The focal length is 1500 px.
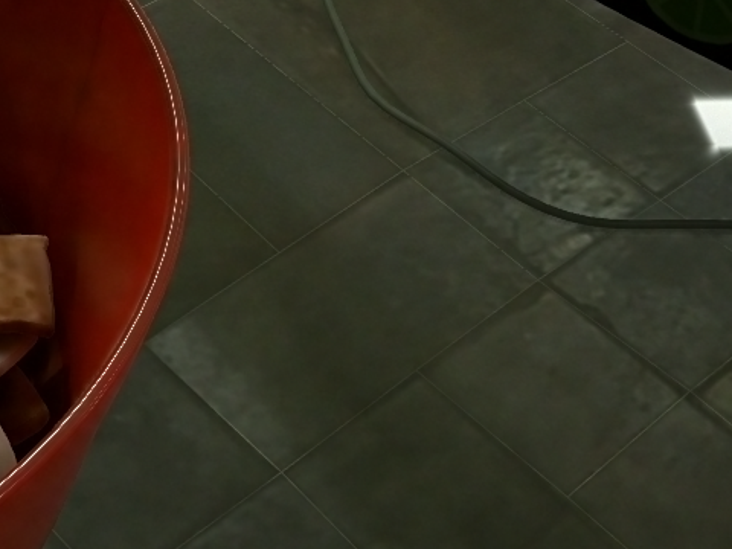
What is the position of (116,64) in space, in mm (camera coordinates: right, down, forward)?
(-28, -24, 169)

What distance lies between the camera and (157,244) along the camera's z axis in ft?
0.48

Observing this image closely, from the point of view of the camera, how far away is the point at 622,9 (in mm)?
253

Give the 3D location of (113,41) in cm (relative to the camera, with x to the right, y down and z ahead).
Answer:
(-2.9, -2.6, 16.9)

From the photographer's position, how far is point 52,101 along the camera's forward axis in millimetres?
181

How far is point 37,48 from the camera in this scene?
7.12 inches

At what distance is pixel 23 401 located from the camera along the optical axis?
0.17m

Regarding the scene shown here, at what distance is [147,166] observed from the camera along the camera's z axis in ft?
0.53

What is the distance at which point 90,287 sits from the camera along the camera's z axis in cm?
17.7

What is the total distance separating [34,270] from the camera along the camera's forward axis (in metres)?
0.18

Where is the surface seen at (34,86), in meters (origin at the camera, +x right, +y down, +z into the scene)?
(-0.041, -0.023, 0.183)

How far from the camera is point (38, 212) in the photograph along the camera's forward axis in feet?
0.62
